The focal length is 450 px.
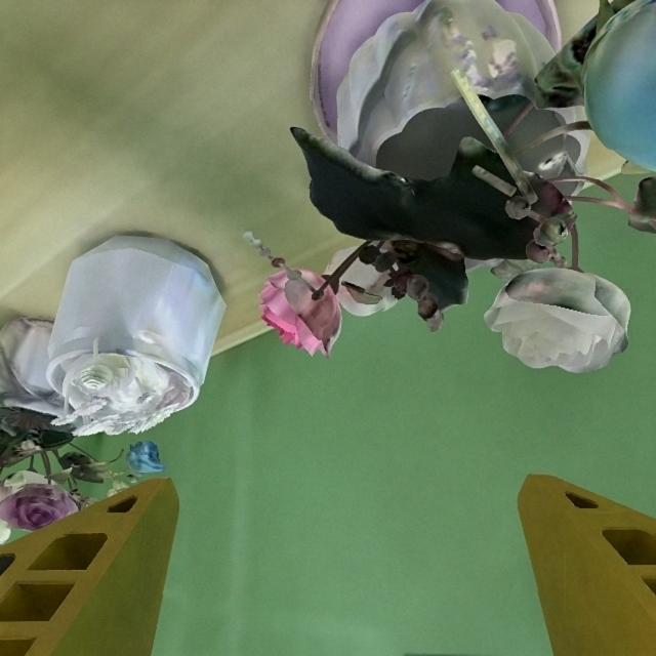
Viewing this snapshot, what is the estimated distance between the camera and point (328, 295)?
0.562 ft

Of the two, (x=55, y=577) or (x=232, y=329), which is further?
(x=232, y=329)

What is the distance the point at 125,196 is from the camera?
0.898ft

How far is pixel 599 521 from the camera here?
0.096 meters

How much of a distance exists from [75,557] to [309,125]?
21.6 cm

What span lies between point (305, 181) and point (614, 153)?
0.179 meters

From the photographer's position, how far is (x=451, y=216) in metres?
0.140

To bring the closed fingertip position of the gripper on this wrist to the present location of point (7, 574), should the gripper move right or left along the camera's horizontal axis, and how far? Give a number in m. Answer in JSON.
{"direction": "left", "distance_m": 0.066}

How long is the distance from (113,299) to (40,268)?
0.106m

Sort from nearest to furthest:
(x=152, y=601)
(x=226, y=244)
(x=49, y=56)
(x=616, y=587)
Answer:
(x=616, y=587)
(x=152, y=601)
(x=49, y=56)
(x=226, y=244)

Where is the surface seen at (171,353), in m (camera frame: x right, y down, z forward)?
(-0.093, 0.015, 0.266)

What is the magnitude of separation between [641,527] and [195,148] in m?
0.251

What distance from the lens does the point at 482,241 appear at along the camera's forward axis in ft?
0.476

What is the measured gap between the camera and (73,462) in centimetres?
36.1

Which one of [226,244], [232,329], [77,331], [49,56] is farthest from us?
[232,329]

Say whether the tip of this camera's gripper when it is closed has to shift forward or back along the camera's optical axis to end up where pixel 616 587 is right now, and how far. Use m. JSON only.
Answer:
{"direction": "back", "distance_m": 0.036}

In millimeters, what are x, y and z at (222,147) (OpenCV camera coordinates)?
(-58, -100, 248)

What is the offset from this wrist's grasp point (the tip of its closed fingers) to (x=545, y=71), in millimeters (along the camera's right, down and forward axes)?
(52, -111, 0)

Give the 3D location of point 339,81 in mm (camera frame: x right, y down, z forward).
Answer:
(6, -120, 218)

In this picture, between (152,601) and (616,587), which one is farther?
(152,601)

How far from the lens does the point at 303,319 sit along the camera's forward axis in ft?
0.532

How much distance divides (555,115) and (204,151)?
177 mm

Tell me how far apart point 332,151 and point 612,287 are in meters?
0.089

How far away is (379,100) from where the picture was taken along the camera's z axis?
0.498ft

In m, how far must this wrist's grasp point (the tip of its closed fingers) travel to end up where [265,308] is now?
0.081

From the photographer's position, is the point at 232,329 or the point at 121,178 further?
the point at 232,329

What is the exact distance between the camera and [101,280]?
270 mm
